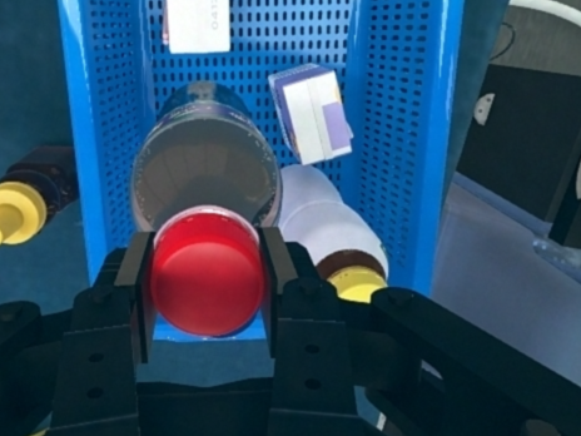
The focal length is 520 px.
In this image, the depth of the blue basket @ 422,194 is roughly 16 inches.
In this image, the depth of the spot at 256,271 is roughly 5 inches.
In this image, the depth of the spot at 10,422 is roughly 4 inches.
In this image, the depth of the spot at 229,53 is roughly 18 inches.
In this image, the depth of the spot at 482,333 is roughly 4 inches.
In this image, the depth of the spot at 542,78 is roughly 23 inches.
